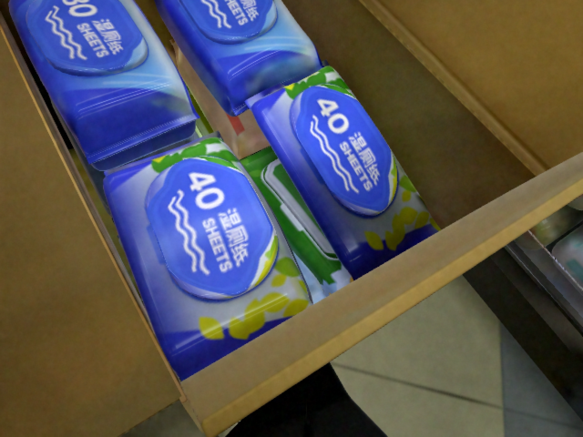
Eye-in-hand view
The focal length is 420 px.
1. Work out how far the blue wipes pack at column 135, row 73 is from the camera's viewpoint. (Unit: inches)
12
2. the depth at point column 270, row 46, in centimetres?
37
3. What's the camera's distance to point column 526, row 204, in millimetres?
94
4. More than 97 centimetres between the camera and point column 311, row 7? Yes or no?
No
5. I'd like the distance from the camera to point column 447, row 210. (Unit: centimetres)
35
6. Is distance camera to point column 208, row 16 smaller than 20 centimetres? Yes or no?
No
